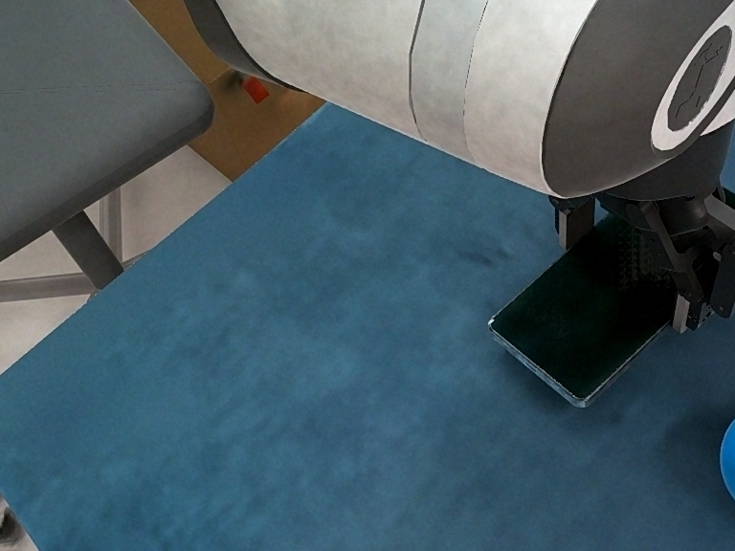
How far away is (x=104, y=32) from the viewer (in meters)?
1.173

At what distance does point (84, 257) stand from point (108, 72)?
1.022 feet

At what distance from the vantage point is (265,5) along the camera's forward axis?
30.6 centimetres

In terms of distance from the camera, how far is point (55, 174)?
1058mm

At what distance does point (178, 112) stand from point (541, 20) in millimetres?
876

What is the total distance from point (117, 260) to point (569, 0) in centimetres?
122.0

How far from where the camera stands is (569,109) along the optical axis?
0.866 ft

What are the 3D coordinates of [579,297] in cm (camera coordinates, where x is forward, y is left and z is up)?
(54.8, -11.8, -1.2)

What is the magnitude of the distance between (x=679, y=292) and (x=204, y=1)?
0.979 ft

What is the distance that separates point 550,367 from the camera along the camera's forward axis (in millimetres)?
527

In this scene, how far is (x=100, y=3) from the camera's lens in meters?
1.206

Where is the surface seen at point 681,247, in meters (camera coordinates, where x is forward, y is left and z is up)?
(0.485, -0.154, 0.014)

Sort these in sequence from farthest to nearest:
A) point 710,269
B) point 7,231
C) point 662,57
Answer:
point 7,231, point 710,269, point 662,57

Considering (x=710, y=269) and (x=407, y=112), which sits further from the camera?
(x=710, y=269)

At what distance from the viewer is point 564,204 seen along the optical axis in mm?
534

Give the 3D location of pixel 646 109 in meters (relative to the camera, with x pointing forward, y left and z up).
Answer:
(0.268, -0.076, 0.045)

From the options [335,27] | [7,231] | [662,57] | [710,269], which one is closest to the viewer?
[662,57]

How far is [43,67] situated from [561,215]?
0.813m

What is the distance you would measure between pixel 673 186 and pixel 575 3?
0.194 metres

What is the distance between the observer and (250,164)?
1537 millimetres

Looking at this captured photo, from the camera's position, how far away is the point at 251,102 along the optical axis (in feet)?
4.800

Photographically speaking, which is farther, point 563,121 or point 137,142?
point 137,142

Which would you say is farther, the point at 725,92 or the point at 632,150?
the point at 725,92
